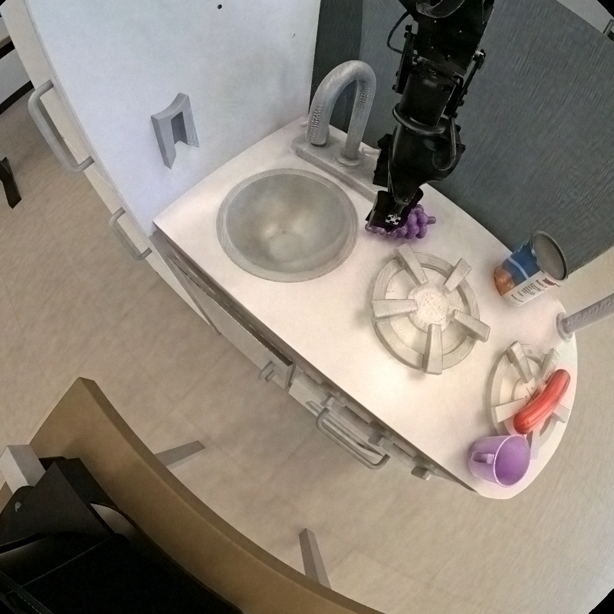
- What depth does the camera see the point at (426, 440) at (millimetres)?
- 245 millimeters
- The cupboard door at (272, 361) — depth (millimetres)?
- 381 millimeters
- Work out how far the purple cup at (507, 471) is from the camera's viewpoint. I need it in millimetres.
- 213 millimeters
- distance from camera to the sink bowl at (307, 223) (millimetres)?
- 375 millimeters
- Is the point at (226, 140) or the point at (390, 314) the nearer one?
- the point at (390, 314)
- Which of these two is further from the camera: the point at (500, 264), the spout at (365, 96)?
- the point at (500, 264)
